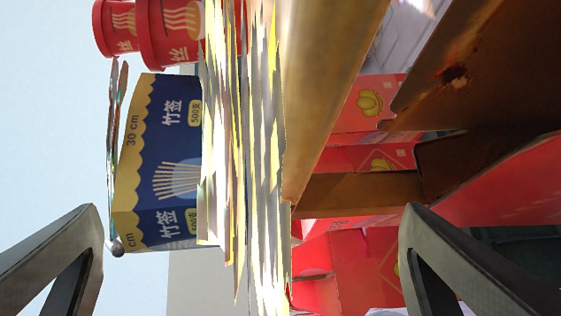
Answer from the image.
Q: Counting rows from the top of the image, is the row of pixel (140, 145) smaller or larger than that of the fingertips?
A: The row number is smaller for pixel (140, 145).
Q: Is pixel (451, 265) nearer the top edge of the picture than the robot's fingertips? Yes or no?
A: No.
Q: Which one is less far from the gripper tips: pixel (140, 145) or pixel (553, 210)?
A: Closest is pixel (140, 145).
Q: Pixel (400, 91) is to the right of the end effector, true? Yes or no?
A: yes
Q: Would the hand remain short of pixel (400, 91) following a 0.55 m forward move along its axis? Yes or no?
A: no
